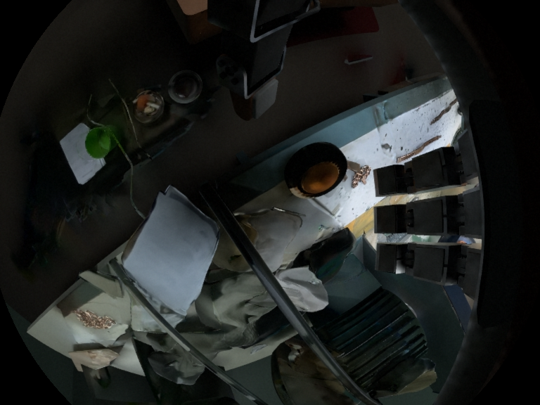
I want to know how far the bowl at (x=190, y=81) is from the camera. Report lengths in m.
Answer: That's 0.440 metres.
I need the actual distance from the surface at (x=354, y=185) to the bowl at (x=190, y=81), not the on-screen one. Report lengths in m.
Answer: It comes to 0.494 metres.
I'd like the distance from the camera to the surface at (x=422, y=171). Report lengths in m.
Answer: 0.128 metres from the camera.
